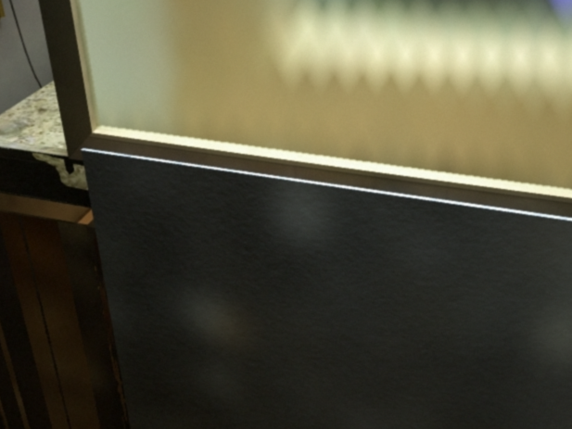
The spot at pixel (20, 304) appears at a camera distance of 51in.
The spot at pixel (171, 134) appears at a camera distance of 40in.
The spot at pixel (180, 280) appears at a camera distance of 44in.
